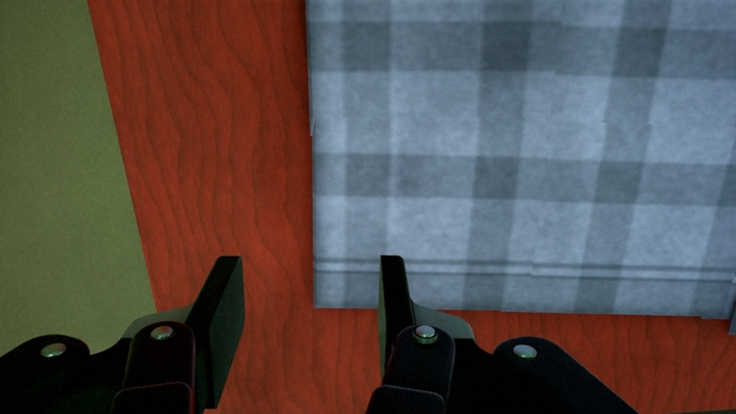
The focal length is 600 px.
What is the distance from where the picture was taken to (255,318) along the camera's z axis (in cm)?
20.9

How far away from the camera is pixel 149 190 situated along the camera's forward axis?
19.2 cm

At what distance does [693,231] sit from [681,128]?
0.036 metres

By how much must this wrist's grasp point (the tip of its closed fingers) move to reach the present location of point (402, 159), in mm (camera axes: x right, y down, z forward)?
(26, -36, 19)

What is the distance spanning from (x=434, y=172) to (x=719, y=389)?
14.0 cm

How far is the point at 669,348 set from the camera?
8.53 inches

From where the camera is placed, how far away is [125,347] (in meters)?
0.123

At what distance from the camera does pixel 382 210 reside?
0.626ft

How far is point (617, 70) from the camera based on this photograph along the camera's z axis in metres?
0.176

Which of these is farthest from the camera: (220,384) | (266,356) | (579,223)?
(266,356)

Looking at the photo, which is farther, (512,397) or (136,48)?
(136,48)

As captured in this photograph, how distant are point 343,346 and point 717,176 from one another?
0.134 m

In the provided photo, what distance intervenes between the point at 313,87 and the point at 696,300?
0.481ft

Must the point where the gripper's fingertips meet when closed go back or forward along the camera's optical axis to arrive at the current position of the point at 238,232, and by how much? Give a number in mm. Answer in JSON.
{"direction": "forward", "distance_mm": 31}

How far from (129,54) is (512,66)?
112 millimetres

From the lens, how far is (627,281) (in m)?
0.201

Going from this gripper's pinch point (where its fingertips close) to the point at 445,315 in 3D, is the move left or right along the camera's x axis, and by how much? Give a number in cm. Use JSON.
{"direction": "right", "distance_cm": 3.3}

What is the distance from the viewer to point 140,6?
17.2 centimetres

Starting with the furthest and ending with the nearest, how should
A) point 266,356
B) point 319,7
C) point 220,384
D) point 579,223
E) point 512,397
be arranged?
point 266,356
point 579,223
point 319,7
point 220,384
point 512,397

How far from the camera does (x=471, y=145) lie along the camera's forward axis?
0.183 m

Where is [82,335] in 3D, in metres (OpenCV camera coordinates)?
(-0.141, 0.063, 0.296)

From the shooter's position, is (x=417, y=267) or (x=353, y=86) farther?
(x=417, y=267)

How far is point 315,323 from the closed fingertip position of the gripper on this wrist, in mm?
48

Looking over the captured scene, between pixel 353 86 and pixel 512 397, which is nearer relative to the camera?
pixel 512 397

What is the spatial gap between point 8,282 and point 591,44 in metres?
0.272

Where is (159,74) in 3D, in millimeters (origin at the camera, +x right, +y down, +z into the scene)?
(-62, -39, 179)

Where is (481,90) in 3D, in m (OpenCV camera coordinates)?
(0.034, -0.034, 0.178)
